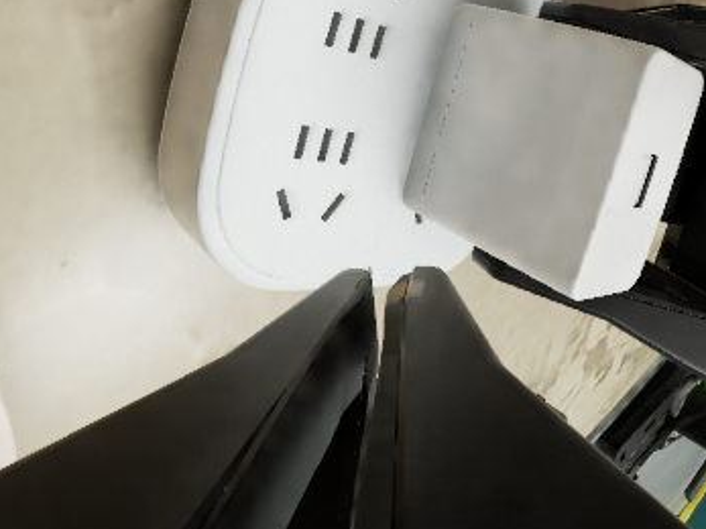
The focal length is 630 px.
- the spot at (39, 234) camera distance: 13.7 centimeters.
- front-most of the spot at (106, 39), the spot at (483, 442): The spot at (483, 442).
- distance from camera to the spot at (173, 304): 16.8 centimeters.
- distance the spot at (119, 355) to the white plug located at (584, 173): 12.6 centimeters.
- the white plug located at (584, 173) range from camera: 11.6 centimeters.
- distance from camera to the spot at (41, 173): 13.1 centimeters.
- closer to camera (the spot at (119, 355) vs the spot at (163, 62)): The spot at (163, 62).
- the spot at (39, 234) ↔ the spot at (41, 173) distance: 1.5 centimeters.
